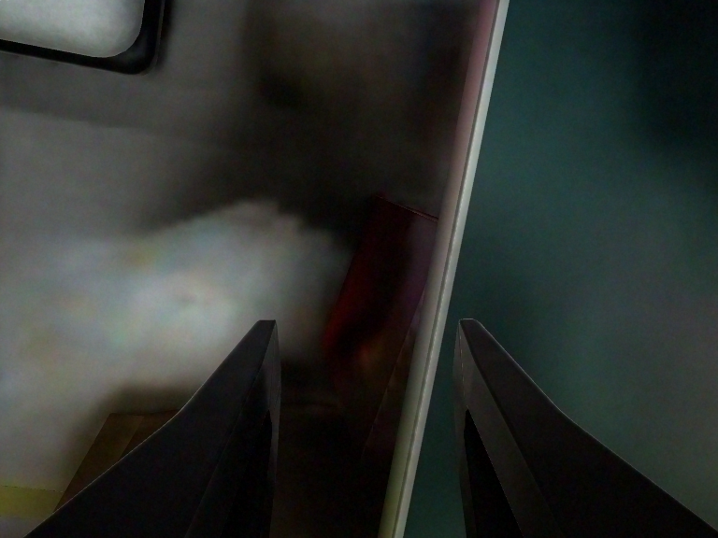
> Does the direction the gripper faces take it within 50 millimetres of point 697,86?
no
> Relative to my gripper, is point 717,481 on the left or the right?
right
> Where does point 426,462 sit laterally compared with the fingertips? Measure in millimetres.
right by 17
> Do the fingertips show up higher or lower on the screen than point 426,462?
higher
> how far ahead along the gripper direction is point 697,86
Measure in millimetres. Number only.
88
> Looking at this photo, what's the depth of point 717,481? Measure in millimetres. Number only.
207
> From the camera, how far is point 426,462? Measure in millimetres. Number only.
195
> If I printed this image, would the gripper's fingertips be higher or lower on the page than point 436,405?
higher
